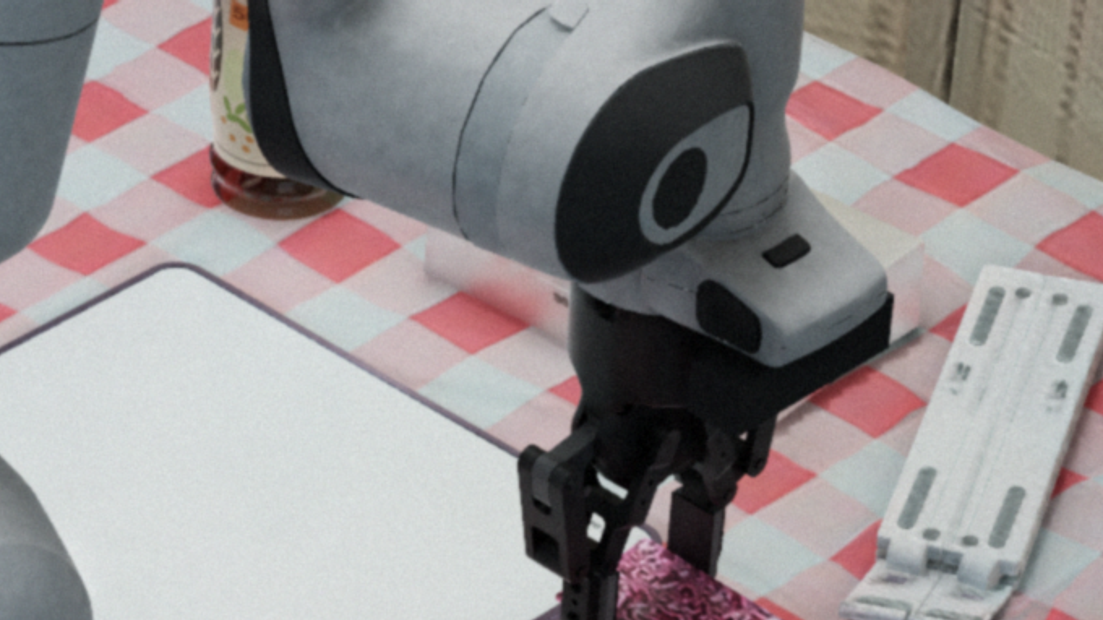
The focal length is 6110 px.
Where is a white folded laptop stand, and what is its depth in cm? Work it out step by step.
Position in the image: (935, 557)
Opposite edges: (919, 427), (1054, 484)
Size in the image = √((1054 − 919)² + (484 − 427)²) = 147 px
Actual size ≈ 6.5 cm
Depth = focal length × actual size ÷ size in the image = 6110 × 6.5 ÷ 147 = 270.2 cm
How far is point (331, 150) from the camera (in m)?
2.271
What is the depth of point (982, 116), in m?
3.111
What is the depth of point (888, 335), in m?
2.379
